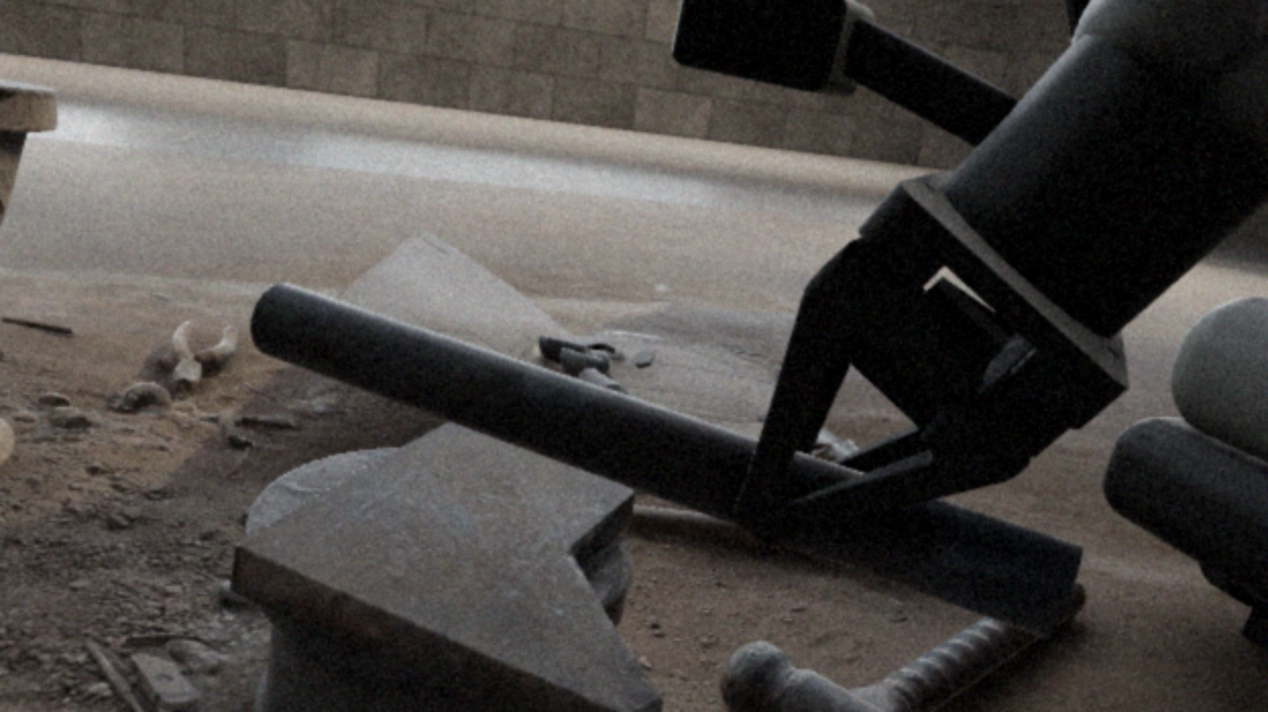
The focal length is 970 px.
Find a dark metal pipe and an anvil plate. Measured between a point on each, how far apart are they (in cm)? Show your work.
Dark metal pipe: pixel (444, 369), depth ≈ 31.9 cm
Anvil plate: pixel (446, 542), depth ≈ 36.6 cm
Gap across the image ≈ 6.0 cm
Depth gap = 36.6 − 31.9 = 4.7 cm
Distance = √(gap across the image² + depth gap²) = √(6.0² + 4.7²) = 7.6 cm
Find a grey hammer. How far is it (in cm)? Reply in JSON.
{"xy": [778, 692], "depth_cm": 45.8}
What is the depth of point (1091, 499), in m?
0.86
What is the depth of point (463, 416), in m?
0.32
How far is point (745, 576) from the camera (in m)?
0.64
